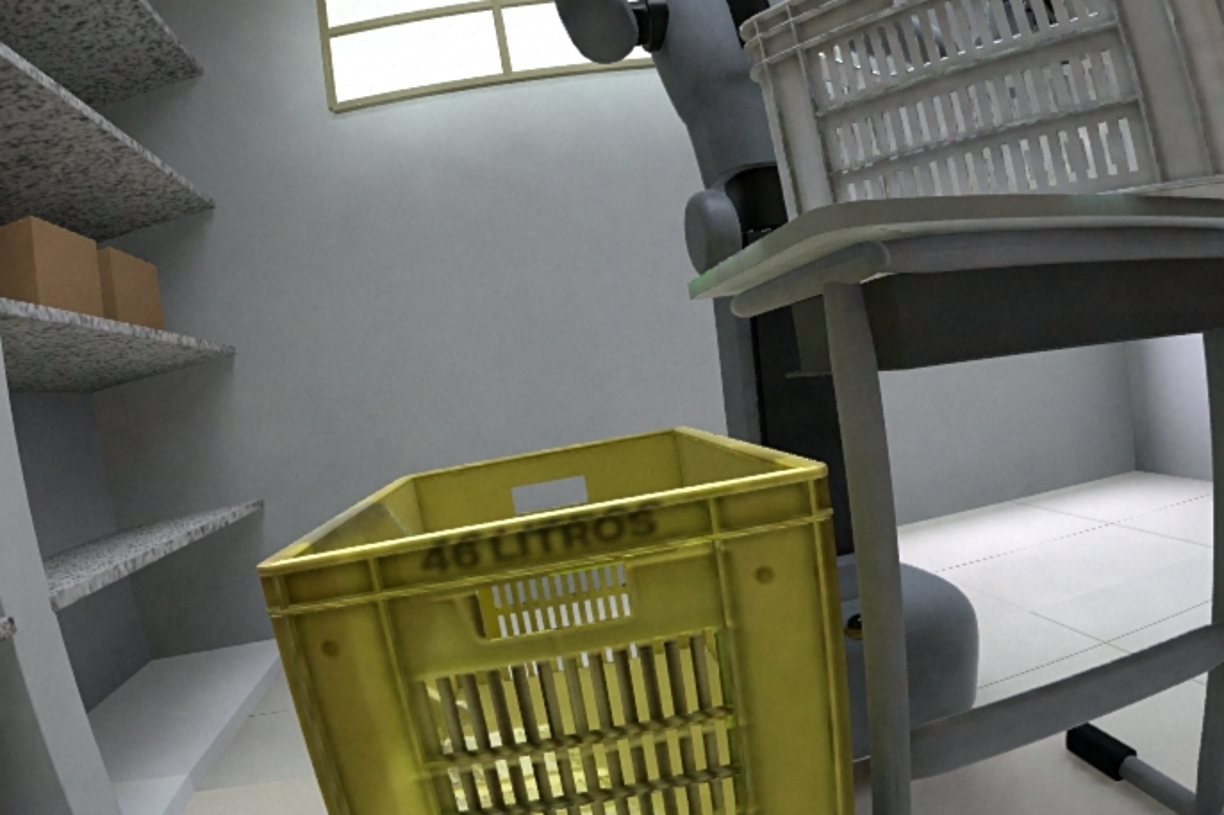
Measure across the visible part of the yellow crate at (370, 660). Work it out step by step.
Real size: about 36.3 cm
Edge pixels: (305, 738), (843, 643)
Apparent size = sqrt((843 - 305)^2 + (738 - 643)^2) = 546 px
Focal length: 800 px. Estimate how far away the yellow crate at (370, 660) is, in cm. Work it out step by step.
Distance from the camera = focal length * real size / apparent size = 800 * 36.3 / 546 = 53.2 cm
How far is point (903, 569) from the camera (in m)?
1.422
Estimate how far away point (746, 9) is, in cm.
104.5
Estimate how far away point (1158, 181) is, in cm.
50.9
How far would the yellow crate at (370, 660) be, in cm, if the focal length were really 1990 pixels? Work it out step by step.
Distance from the camera = focal length * real size / apparent size = 1990 * 36.3 / 546 = 132.3 cm
